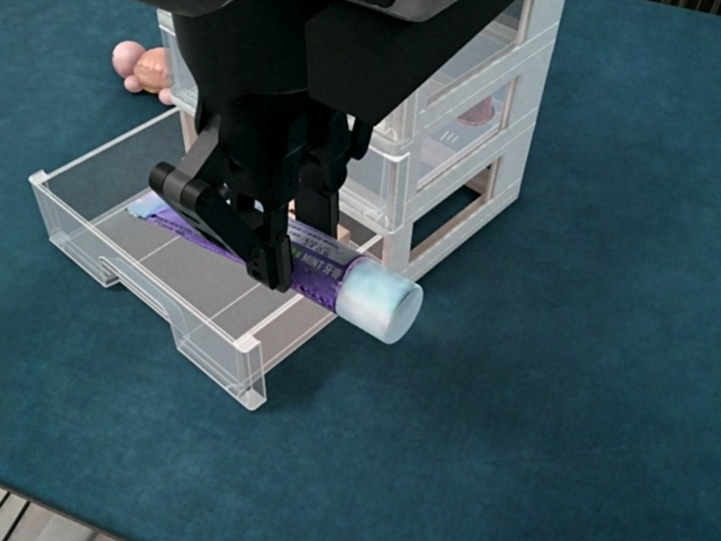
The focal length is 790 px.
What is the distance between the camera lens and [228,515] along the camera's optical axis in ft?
1.37

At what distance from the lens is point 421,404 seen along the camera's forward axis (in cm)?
47.2

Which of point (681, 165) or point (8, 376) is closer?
point (8, 376)

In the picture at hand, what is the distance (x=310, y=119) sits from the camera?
33.2cm

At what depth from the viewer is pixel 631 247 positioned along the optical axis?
1.885 ft

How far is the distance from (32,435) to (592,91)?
53.9 centimetres

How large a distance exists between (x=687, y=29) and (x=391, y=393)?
0.54m

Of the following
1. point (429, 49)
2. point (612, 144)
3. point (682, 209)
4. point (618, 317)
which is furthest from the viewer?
point (612, 144)

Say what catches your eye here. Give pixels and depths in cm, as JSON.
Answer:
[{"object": "purple toothpaste tube", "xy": [327, 266], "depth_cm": 37.3}]

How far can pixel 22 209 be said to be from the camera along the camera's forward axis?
1.903ft

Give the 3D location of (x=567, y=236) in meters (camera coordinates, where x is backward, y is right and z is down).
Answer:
(-0.580, 0.150, -0.024)

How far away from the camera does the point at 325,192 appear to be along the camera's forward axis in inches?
14.96

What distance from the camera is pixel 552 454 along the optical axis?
452 mm

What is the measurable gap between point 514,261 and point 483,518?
0.658 feet

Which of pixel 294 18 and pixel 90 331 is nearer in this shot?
pixel 294 18

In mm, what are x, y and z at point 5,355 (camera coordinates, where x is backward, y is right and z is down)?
(-486, -222, 53)

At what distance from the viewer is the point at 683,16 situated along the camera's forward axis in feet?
2.67

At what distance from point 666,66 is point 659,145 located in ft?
0.42
